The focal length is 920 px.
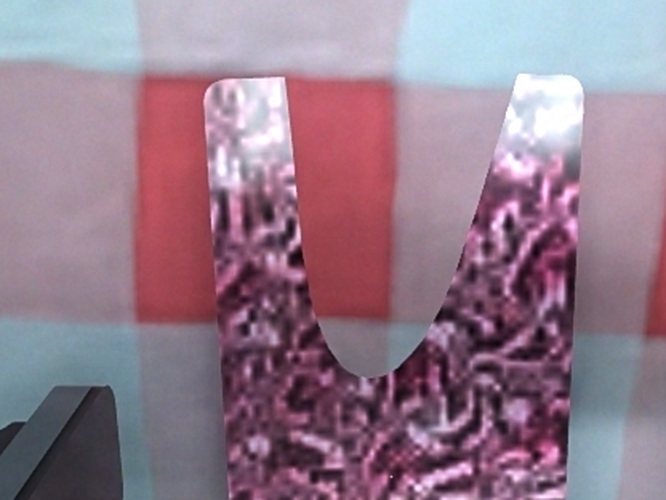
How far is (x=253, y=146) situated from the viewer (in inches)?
5.47

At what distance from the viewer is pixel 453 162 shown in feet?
0.458

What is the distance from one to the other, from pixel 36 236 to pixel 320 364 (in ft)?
0.161

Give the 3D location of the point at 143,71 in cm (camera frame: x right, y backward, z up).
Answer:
(-2.8, -13.8, 2.7)

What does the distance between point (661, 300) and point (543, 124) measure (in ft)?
0.117

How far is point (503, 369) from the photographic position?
0.489ft

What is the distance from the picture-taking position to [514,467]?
0.505 feet

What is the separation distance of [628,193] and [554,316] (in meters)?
0.023

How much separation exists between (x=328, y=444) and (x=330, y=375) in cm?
1.2

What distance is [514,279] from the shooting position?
144 mm

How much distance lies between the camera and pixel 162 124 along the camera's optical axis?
0.459 ft

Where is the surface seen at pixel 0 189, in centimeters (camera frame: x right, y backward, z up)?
(-5.1, -14.5, 0.9)

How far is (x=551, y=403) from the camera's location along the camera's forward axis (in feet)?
0.492

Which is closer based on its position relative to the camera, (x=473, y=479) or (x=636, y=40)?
(x=636, y=40)

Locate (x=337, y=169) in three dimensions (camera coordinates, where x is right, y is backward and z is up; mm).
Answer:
(1, -141, 12)

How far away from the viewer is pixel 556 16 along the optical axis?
132 mm

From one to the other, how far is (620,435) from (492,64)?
0.217 feet

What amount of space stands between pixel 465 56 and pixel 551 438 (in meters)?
0.064

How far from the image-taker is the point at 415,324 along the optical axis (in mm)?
148
